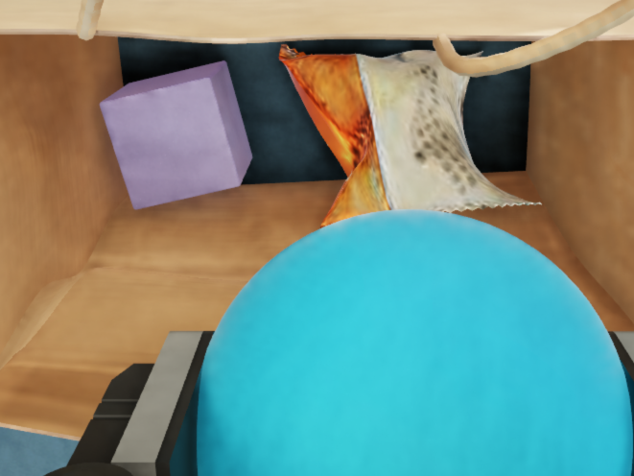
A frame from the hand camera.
The orange white packet at (369, 132) — depth? Give it in inches. Just the number.

14.8

Distance of the blue ball at (455, 349) from the lens? Give it in inches. Just the number.

3.9

In terms of distance to the camera, which is greater: the purple cube at (185, 114) or the spot at (284, 360)?

purple cube at (185, 114)

I want to know how far the spot at (548, 217) is from the camera. Give it in inches. Just the number.

14.9

Is the spot at (332, 121) in front of the spot at (406, 387), as seen from the camera? Yes or no?

No

Looking at this photo, what's the depth of the spot at (25, 99)? Give it in inches. Just the number.

11.6

Can you tell how far the spot at (343, 263) is from the camera? Give it in inches. Just the number.

4.4

Kindly provide the distance between the blue ball at (455, 349) and the orange white packet at (369, 132). Give it in inches. Just the number.

11.1

